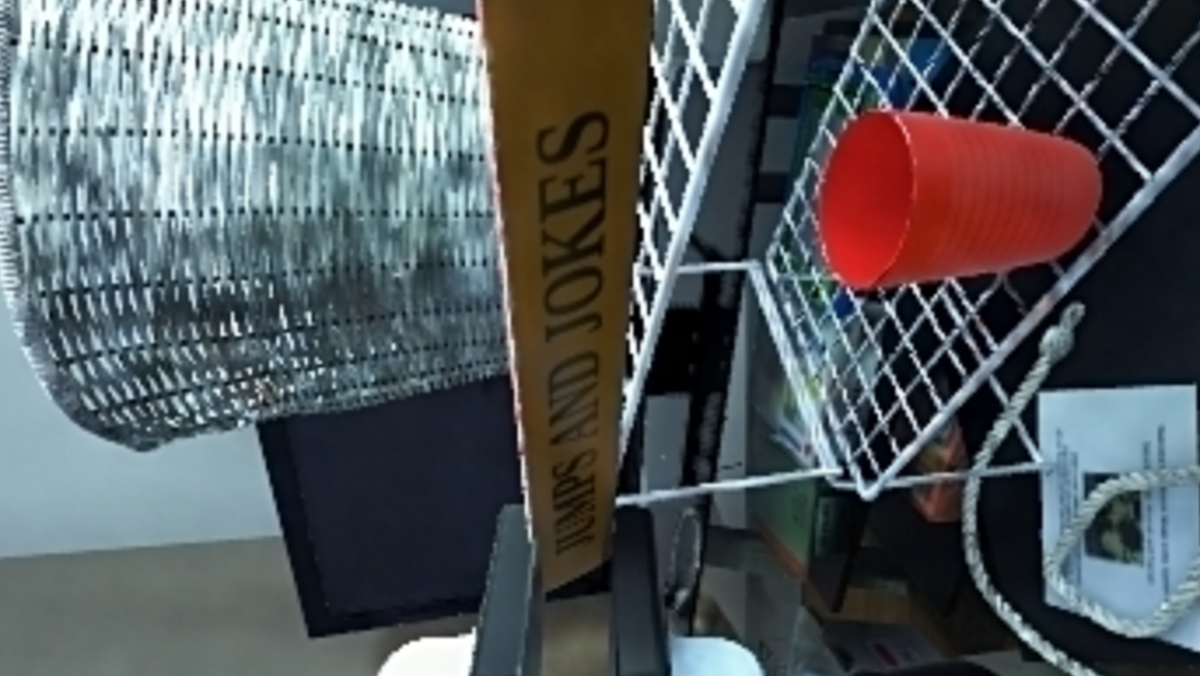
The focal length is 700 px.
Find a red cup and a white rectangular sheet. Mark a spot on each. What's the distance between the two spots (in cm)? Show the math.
Red cup: at (904, 166), depth ≈ 34.1 cm
White rectangular sheet: at (1121, 432), depth ≈ 51.2 cm
Difference in the image plane ≈ 26.8 cm
Depth difference = 51.2 - 34.1 = 17.1 cm
Distance = √(difference in the image plane² + depth difference²) = √(26.8² + 17.1²) = 31.8 cm
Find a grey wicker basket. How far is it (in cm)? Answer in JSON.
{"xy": [327, 194], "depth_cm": 33.7}
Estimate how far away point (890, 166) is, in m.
0.341
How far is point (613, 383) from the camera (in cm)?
9.1
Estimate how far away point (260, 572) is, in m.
1.464
